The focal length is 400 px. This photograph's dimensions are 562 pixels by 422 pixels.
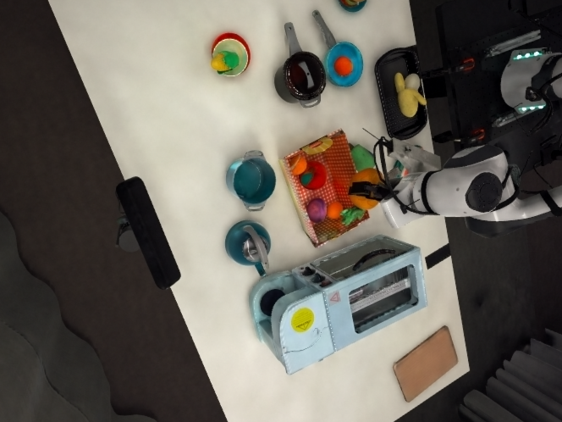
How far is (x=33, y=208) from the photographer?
1.54 m

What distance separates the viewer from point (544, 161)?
4.635 ft

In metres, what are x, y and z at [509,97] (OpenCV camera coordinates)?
(0.673, -0.336, 1.205)

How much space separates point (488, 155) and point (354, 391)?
0.95 metres

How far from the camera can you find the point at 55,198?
1.57 m

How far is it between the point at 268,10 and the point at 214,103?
0.27m

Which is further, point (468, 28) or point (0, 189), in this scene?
point (0, 189)

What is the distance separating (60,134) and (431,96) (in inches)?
58.40

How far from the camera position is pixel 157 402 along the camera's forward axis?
1.88 metres

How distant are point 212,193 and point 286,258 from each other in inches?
11.44

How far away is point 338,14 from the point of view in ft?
3.58

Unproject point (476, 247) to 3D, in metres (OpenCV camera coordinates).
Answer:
(1.252, 0.236, 2.584)

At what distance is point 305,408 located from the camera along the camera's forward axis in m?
1.28

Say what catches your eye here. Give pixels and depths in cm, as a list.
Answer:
- light blue toaster oven [286,316]: 94.2 cm
- dark grey pot [279,83]: 100.4 cm
- large orange toy fruit [360,208]: 100.8 cm
- pot lid [301,85]: 97.6 cm
- teal pot [255,184]: 107.6 cm
- flat rectangular board [432,365]: 146.9 cm

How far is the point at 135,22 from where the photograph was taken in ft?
2.95

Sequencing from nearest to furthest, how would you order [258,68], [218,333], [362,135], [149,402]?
[258,68] < [218,333] < [362,135] < [149,402]

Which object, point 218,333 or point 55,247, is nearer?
point 218,333

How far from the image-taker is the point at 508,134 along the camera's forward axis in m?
1.33
